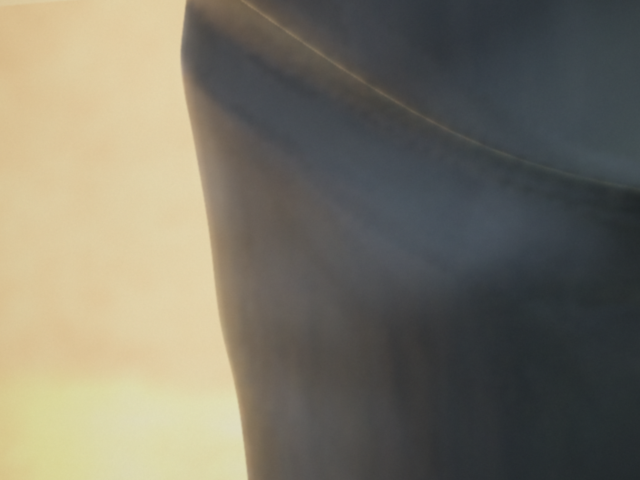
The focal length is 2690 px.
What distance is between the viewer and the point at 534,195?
2.554 ft

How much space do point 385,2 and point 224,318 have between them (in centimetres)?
24.7

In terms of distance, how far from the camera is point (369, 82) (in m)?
0.797

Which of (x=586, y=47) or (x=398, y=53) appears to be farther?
(x=398, y=53)

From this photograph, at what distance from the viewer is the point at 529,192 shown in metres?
0.779

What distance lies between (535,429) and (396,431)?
7.1cm

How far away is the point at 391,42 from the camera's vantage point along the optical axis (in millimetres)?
778

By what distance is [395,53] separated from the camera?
777 mm

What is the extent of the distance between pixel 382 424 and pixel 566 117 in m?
0.169

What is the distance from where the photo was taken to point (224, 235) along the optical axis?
964 mm

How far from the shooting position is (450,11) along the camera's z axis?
2.469ft

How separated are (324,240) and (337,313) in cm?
2.5

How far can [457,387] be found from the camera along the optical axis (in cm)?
81.7

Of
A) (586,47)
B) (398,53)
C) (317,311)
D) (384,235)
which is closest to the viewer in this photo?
(586,47)

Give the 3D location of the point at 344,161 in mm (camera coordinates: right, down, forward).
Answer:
(8, -25, 851)

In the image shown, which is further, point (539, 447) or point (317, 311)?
point (317, 311)

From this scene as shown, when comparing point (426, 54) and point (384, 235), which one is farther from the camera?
point (384, 235)

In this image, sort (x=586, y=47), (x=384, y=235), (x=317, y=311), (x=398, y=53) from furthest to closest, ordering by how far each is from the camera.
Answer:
(x=317, y=311) > (x=384, y=235) > (x=398, y=53) > (x=586, y=47)

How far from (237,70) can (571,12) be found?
0.217 m

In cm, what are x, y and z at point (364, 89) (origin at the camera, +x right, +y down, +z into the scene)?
(1.4, -4.7, 83.2)

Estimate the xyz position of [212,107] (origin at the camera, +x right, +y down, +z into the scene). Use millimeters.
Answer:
(-37, -46, 940)

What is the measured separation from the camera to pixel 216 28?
942 millimetres

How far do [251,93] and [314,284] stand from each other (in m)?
0.072
